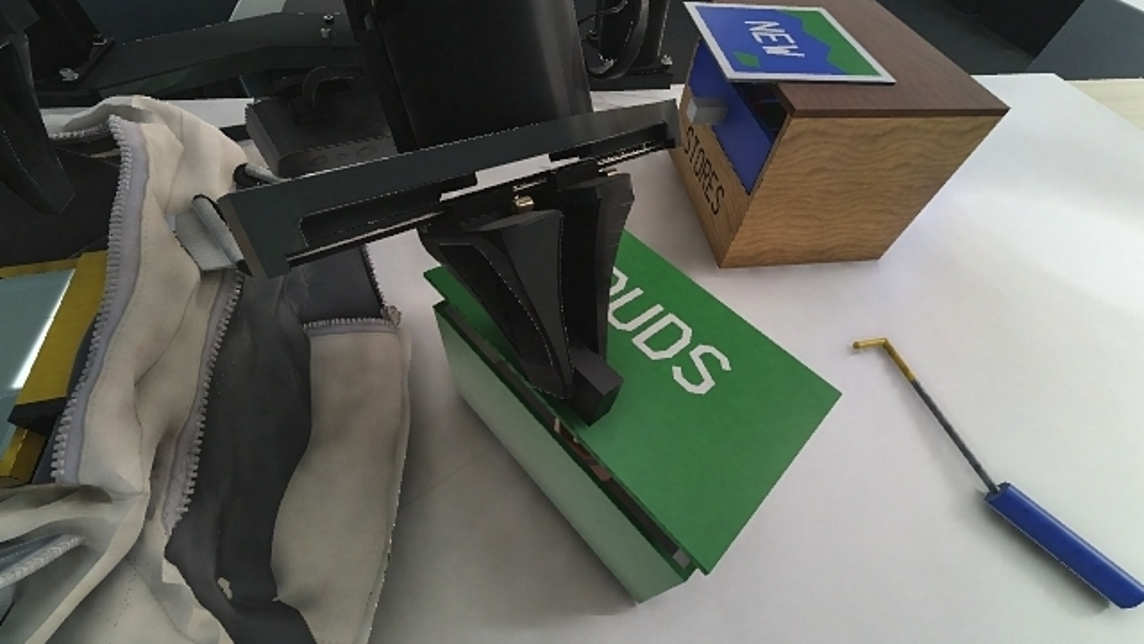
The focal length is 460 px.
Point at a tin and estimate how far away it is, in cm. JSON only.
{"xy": [678, 414], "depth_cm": 19.0}
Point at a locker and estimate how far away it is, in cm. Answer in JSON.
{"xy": [917, 127], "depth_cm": 29.8}
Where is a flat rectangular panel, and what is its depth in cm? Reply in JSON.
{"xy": [778, 45], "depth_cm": 31.9}
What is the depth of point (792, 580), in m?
0.25
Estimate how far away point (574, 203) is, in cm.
15.1
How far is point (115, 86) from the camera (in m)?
0.46
